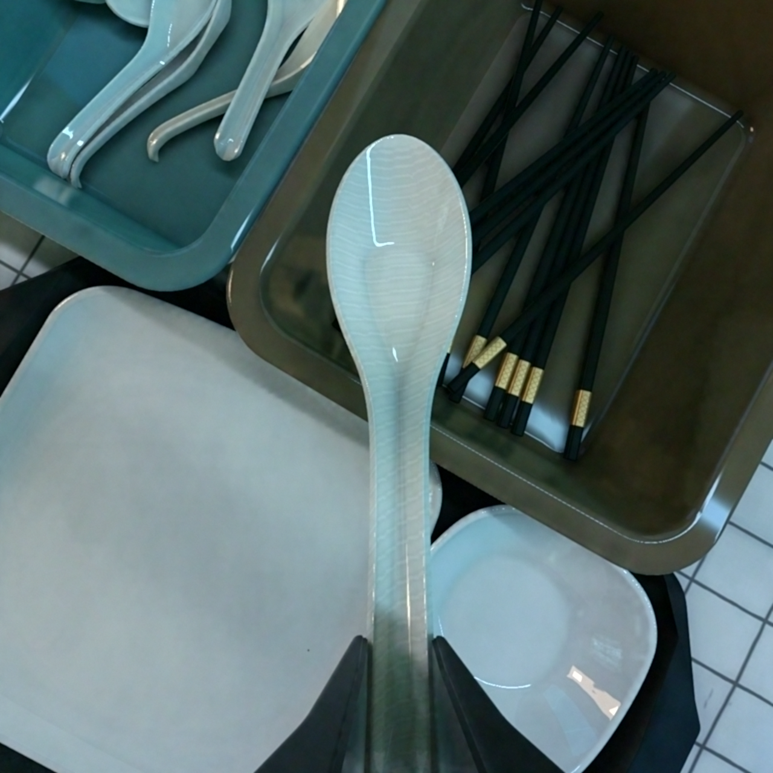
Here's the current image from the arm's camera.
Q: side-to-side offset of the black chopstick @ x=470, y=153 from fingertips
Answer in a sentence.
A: The side offset from the fingertips to the black chopstick @ x=470, y=153 works out to 4.7 cm to the right.
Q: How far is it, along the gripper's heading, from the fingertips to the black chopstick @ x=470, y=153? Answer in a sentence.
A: Ignoring sideways offset, the black chopstick @ x=470, y=153 is ahead of the fingertips along the gripper's pointing direction by 26.0 cm.
